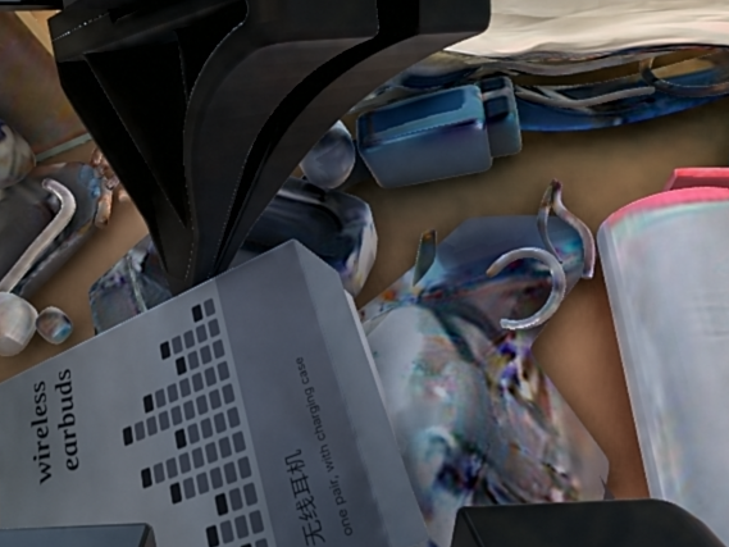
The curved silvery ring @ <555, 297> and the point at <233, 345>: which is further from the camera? the curved silvery ring @ <555, 297>
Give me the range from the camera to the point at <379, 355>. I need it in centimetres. 19.1 cm
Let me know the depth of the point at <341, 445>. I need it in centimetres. 13.1 cm
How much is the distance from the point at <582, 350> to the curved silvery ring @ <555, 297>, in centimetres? 2.4 cm
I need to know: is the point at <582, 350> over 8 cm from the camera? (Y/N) Y
